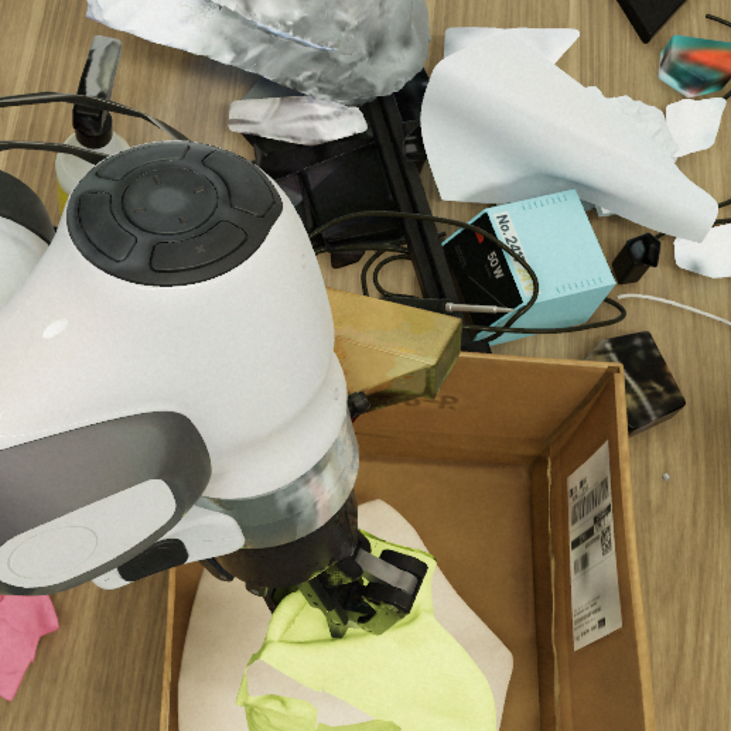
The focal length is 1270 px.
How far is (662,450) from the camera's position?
1313 millimetres

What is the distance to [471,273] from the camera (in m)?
1.29

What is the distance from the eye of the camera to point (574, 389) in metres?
1.08

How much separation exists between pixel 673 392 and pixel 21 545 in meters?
0.98

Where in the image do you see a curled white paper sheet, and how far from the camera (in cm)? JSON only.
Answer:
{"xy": [519, 149], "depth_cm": 127.2}

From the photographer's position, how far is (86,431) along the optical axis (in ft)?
1.36

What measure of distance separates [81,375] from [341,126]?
3.182ft

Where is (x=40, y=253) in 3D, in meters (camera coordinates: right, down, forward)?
(-0.125, -0.043, 0.478)

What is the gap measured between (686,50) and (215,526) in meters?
1.14

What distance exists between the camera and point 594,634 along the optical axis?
1.03 metres

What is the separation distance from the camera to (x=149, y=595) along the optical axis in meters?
1.17

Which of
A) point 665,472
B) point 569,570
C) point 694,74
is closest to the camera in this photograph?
point 569,570

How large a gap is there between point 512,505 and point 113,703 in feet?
1.39

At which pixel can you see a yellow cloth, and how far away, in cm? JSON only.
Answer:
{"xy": [419, 686], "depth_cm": 69.5}

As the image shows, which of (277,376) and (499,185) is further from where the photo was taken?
(499,185)

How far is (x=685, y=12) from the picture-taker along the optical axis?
1.54 meters

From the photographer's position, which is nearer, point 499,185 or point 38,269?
point 38,269

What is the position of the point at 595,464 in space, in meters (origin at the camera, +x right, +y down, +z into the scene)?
(0.189, 0.082, 1.065)

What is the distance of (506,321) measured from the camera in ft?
4.17
